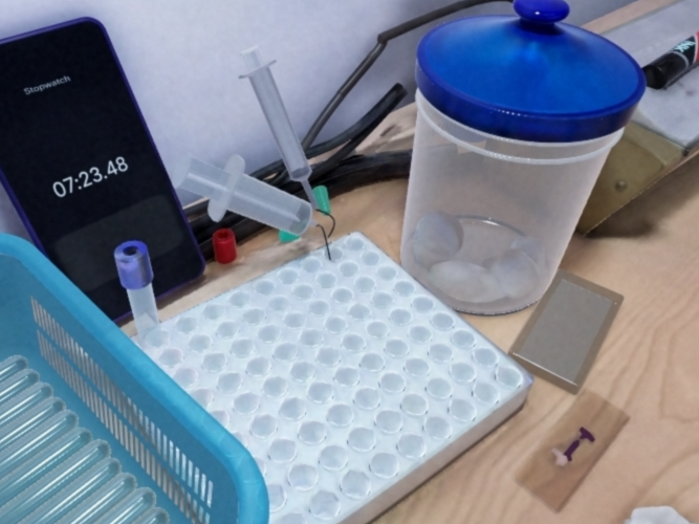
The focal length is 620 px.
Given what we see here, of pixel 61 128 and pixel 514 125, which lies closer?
pixel 514 125

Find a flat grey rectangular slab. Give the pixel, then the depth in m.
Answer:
(550, 356), 0.351 m

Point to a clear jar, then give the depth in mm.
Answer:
(460,191), 321 mm

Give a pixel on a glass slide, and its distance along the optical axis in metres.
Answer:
(582, 426), 0.329 metres

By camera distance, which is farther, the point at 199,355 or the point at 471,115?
the point at 199,355

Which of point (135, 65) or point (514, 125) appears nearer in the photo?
point (514, 125)

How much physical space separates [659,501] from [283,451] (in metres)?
0.183

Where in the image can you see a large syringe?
(246,188)

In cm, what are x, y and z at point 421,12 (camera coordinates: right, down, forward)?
(5.9, -20.5, 51.3)

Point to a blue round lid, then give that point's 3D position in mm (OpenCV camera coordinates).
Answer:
[486, 87], at (63, -81, 289)

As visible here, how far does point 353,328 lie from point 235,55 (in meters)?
0.201

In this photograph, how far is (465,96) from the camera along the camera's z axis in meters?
0.287

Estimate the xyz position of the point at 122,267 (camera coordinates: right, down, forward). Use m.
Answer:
(-0.105, 0.003, 0.284)

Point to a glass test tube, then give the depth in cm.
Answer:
(29, 500), 26.9 cm

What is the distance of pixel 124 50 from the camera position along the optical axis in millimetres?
354

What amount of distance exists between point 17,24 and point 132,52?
65mm

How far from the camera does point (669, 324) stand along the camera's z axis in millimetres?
387

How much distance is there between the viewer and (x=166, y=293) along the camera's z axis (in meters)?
0.366

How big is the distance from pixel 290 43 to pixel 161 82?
0.101m

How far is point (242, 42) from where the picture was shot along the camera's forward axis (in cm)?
40.7

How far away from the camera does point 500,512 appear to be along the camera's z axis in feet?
0.963

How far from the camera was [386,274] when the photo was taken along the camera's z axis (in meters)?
0.382

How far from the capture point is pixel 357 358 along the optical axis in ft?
1.070
